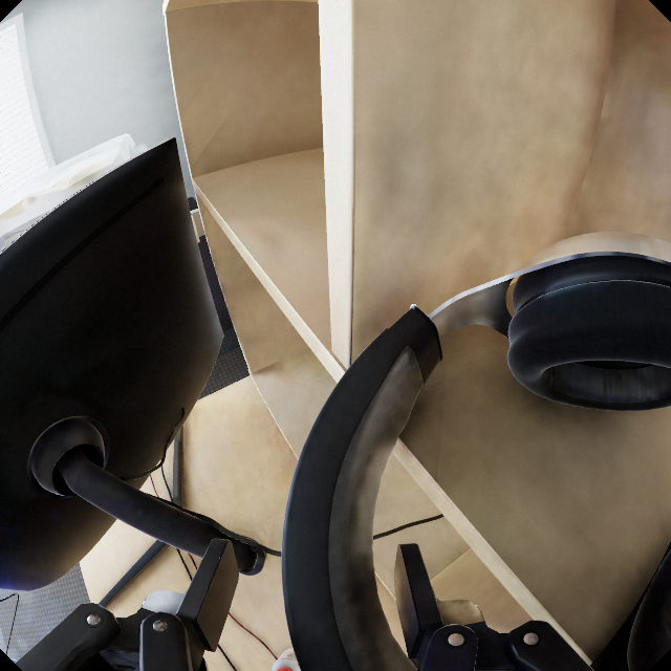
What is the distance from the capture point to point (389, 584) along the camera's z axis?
41.8 centimetres

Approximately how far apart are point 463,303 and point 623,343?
7.0cm

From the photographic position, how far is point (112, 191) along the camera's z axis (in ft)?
0.82

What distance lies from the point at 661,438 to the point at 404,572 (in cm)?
17.8

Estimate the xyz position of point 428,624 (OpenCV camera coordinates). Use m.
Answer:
(0.024, 0.073, 0.054)

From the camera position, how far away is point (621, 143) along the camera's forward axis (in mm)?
132

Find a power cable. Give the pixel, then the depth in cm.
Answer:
(279, 554), 26.9 cm

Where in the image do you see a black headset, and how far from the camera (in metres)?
(580,285), 0.080 metres

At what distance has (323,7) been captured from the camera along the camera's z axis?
5.4cm

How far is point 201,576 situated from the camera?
69 mm

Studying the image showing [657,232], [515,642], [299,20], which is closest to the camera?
[515,642]

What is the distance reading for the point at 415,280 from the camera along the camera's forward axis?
13.6 cm

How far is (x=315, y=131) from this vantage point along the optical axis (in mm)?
441

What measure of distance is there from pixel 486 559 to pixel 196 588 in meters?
0.11

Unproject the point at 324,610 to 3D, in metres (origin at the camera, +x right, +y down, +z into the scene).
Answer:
(-0.003, 0.076, 0.064)

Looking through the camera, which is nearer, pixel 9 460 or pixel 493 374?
pixel 493 374

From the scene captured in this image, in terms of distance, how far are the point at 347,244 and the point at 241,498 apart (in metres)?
0.59

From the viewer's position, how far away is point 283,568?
74 millimetres

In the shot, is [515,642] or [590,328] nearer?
[515,642]
